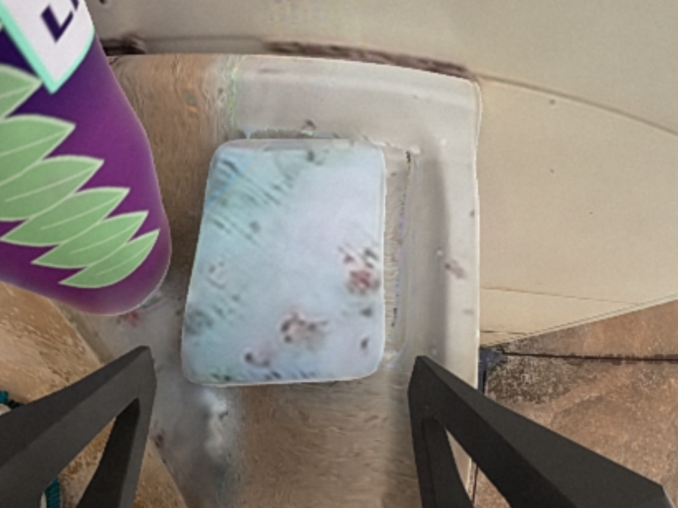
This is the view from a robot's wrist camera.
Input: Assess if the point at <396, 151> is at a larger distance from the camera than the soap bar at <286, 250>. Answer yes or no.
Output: Yes
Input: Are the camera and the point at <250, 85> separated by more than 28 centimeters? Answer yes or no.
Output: No
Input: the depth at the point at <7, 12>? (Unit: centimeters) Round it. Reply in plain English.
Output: The point at <7, 12> sits 4 centimeters from the camera.
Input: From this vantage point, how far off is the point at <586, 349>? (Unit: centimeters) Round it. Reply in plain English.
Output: The range from the camera to the point at <586, 349> is 106 centimeters.
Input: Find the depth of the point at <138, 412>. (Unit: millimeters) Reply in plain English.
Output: Seen from the camera, the point at <138, 412> lies at a depth of 96 millimeters.
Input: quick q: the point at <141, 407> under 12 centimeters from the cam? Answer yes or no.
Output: Yes
